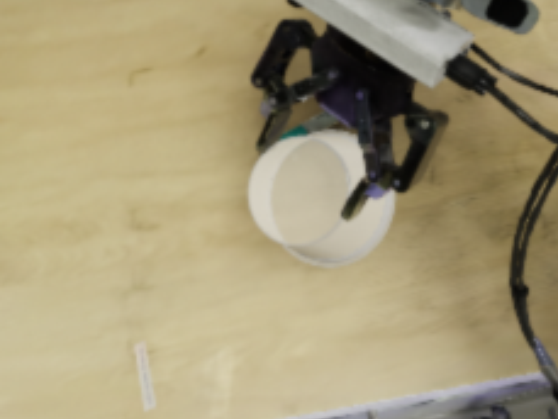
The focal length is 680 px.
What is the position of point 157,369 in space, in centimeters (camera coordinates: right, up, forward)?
(-10.1, -13.3, 62.7)

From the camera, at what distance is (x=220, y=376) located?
0.618 m

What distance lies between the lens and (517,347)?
59.8 centimetres

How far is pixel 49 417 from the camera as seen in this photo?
2.032 feet

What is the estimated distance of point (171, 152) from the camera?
72.6 centimetres

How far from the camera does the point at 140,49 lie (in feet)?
2.608

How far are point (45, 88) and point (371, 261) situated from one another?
0.413 m

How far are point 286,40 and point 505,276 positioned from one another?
310 millimetres

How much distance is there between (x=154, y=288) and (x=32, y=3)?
16.36 inches

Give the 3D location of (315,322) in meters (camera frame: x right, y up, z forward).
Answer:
(0.035, -0.099, 0.629)

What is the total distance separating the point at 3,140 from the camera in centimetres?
75.4

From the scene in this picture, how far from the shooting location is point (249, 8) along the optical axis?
31.88 inches

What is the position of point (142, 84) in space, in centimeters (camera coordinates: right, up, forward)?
(-15.1, 14.2, 77.1)

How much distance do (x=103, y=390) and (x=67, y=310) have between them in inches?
3.29

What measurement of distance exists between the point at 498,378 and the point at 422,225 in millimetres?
153

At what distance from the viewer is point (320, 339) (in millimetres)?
621

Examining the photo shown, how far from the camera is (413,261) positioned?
2.111ft

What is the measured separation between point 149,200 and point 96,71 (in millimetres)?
186
